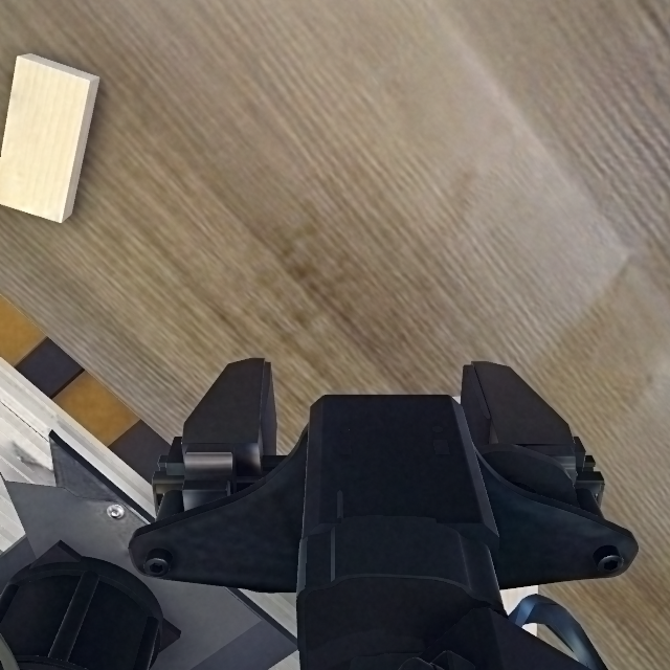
> distance camera the flat wooden block near (x=53, y=148)
12.3 inches.
> distance camera point (x=351, y=4)
12.0 inches.
> distance camera point (x=655, y=366)
14.7 inches.
> distance camera point (x=446, y=521)
4.3 inches.
> distance camera point (x=219, y=26)
12.1 inches.
> distance camera point (x=103, y=60)
12.3 inches.
> Say how far point (x=103, y=60) is from the flat wooden block near (x=53, y=148).
1.6 inches.
> In this picture, how far from the camera is point (x=300, y=358)?
14.5 inches.
